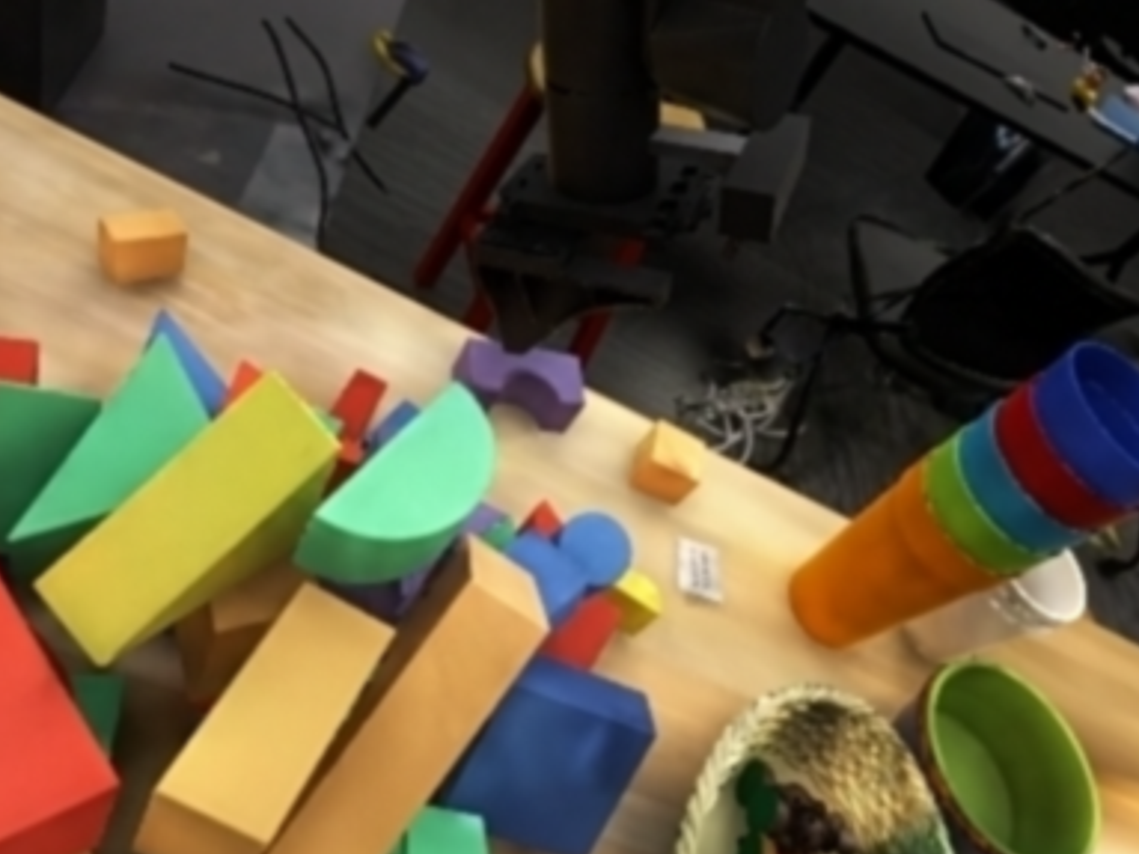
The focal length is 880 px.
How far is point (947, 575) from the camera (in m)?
0.508
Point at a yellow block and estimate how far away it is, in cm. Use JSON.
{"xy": [239, 492], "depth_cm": 29.0}
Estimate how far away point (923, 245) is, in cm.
217.3
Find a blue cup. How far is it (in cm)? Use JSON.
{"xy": [1101, 435], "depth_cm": 42.5}
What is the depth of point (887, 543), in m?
0.531
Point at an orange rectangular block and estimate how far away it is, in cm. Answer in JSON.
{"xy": [373, 807], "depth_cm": 30.7}
